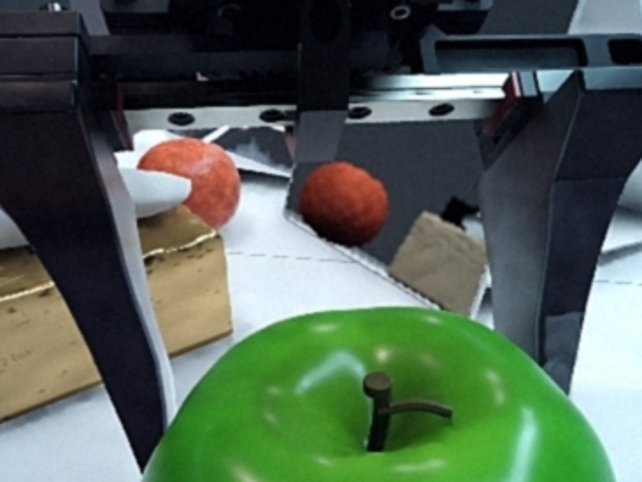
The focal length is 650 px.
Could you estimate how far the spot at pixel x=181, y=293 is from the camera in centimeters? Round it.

32 centimeters.

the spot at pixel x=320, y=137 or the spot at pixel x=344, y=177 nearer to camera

The spot at pixel x=320, y=137.

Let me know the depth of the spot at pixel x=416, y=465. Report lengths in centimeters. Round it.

9 centimeters.

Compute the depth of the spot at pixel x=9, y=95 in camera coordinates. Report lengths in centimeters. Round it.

11 centimeters.

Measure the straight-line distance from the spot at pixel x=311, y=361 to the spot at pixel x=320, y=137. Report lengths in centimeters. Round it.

6 centimeters.

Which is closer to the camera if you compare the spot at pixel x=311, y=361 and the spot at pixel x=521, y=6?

The spot at pixel x=311, y=361.

